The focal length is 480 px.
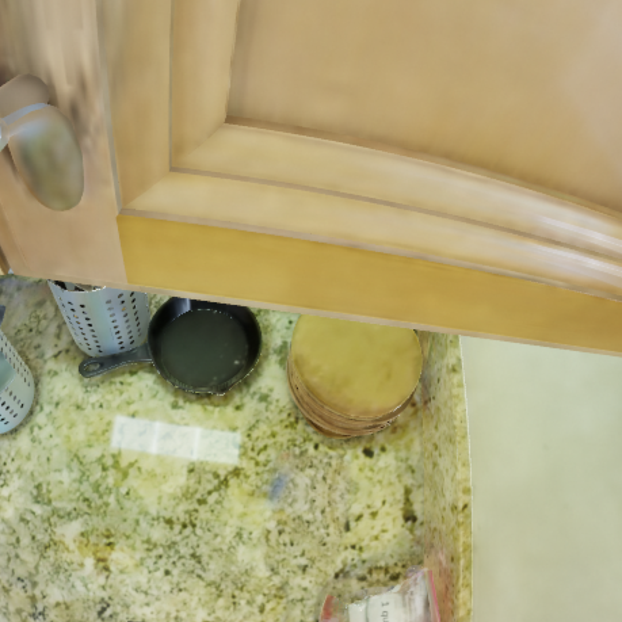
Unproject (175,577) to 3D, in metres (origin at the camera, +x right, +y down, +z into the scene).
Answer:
(-0.158, 0.323, 0.497)

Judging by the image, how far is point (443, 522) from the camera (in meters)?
0.544

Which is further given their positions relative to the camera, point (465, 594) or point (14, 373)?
point (465, 594)

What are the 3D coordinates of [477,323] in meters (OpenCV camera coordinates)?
(0.045, 0.003, 0.123)

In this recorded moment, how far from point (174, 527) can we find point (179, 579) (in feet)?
0.216

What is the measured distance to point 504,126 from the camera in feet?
0.272

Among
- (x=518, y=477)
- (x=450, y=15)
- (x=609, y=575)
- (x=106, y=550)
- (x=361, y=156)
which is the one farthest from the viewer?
(x=106, y=550)

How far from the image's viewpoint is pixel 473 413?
573mm

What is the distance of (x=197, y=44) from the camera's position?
6.4cm

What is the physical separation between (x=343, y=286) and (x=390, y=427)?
0.587 metres

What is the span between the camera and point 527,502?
1.393 ft

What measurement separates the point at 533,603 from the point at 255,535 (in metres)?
0.337

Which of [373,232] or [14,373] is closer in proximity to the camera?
[373,232]

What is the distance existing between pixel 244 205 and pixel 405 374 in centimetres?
55.3

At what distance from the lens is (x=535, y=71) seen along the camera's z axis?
0.235 ft

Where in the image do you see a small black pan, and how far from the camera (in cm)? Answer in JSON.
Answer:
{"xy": [220, 335], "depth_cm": 67.3}

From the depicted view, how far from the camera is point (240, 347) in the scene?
26.38 inches

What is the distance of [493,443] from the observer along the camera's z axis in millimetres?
513
